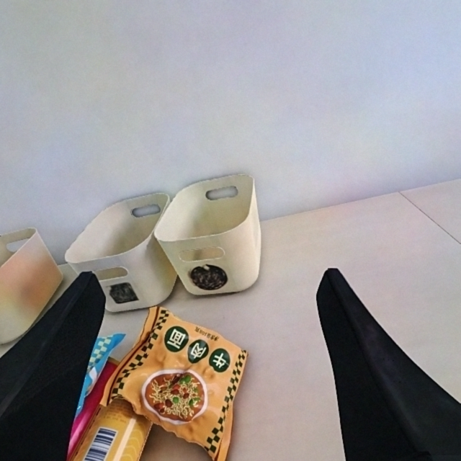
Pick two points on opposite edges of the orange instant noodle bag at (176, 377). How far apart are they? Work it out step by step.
True size: about 14.4 cm
Endpoints: (128, 353), (232, 405)
Apparent size = sqrt((232 - 128)^2 + (405 - 353)^2) = 116 px
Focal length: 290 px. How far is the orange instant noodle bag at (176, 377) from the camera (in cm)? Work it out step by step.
Depth = focal length * true size / apparent size = 290 * 14.4 / 116 = 36.0 cm
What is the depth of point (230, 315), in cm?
50.2
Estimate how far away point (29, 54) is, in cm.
54.9
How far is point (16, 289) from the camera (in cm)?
58.6
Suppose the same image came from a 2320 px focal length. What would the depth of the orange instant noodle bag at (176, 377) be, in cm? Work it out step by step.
Depth = focal length * true size / apparent size = 2320 * 14.4 / 116 = 288.0 cm
